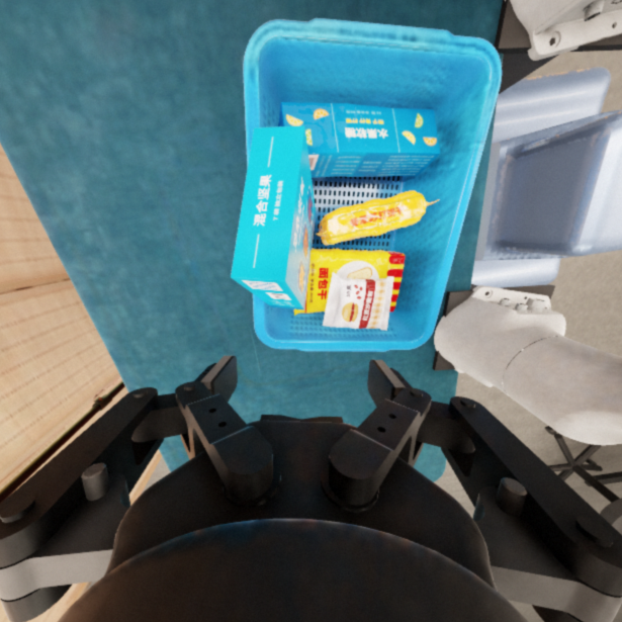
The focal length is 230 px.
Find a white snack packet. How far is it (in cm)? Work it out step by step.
Location: (365, 308)
Edges: (327, 299), (390, 303)
Span in the image = sqrt((390 - 327)**2 + (303 - 299)**2) = 63 px
Real span ~ 9.7 cm
Distance from the camera = focal length * real span / span in the image = 230 * 9.7 / 63 = 35.4 cm
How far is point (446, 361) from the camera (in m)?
0.48
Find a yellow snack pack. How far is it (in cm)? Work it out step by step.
Location: (347, 224)
Edges: (319, 230), (432, 204)
Span in the image = sqrt((432 - 319)**2 + (230 - 204)**2) = 116 px
Real span ~ 15.7 cm
Distance from the camera = focal length * real span / span in the image = 230 * 15.7 / 116 = 31.1 cm
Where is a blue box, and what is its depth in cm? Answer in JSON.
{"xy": [275, 240], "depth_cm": 20.7}
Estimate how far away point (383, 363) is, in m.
0.14
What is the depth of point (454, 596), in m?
0.02
